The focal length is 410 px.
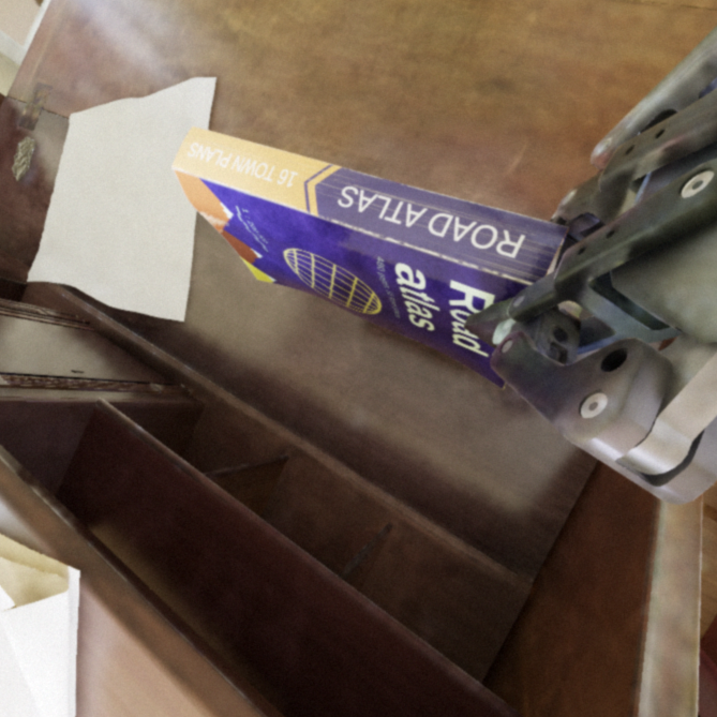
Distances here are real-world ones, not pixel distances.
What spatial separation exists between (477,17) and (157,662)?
1.800ft

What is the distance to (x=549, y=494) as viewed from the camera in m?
0.330

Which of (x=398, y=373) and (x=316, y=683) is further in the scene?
(x=398, y=373)

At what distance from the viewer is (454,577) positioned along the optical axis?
0.342 m

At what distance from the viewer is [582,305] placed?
114 mm

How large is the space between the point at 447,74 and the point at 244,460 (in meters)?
0.440

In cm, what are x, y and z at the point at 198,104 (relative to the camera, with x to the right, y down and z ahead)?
(-19.9, -31.5, 50.2)

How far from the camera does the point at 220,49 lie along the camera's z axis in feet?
1.674

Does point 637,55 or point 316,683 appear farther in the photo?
point 637,55

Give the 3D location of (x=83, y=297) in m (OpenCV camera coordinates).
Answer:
(-0.370, -0.082, 0.537)

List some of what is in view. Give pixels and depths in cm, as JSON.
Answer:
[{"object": "paperback book", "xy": [309, 242], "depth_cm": 19.5}, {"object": "white paper sheet", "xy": [132, 247], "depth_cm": 51.5}]

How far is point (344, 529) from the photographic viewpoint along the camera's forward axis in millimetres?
377

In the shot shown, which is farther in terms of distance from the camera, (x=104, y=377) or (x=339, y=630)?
(x=104, y=377)

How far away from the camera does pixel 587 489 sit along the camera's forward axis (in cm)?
31.9

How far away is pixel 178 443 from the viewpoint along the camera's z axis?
0.433m

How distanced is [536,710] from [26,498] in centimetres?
27.3

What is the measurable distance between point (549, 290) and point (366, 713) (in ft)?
0.819

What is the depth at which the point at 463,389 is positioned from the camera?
362mm
